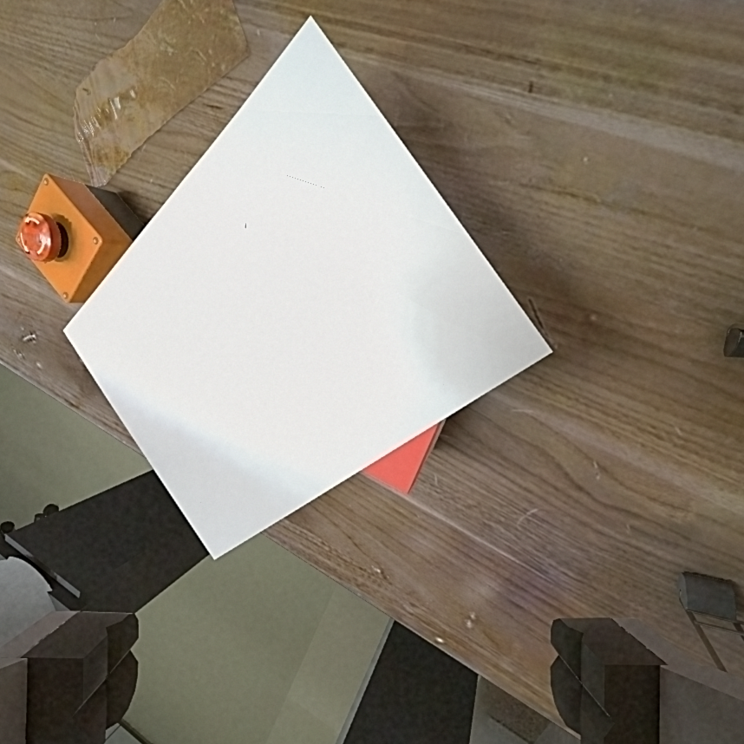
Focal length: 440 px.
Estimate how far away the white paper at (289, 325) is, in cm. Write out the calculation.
True span ≈ 21.6 cm
Endpoints: (184, 178), (383, 456)
Span in pixels = √((383 − 184)² + (456 − 178)²) = 342 px
Depth = focal length × true span ÷ span in pixels = 440 × 21.6 ÷ 342 = 27.8 cm
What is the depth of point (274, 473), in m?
0.296
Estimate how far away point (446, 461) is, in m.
0.337
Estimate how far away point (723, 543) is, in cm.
28.0
